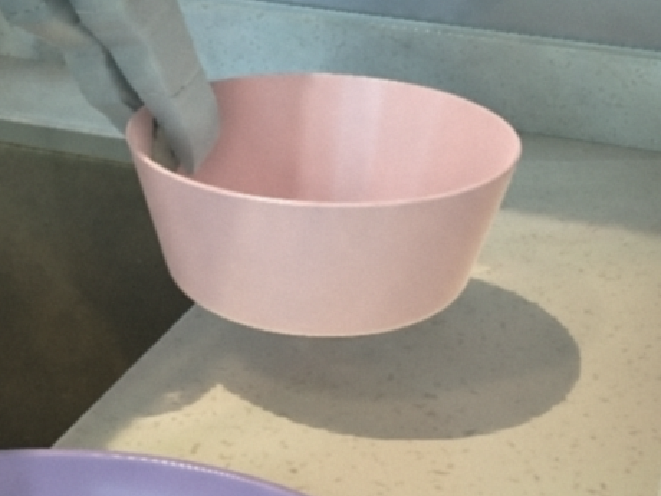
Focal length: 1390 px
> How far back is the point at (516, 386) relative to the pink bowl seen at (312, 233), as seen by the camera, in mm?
64 millimeters
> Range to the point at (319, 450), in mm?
393 millimeters
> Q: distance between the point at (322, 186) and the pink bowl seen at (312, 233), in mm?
106 millimeters
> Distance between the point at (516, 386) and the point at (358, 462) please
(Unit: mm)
69 millimeters
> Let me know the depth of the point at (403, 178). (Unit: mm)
465 millimeters
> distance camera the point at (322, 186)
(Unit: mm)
473 millimeters
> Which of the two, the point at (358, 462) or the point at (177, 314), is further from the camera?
the point at (177, 314)
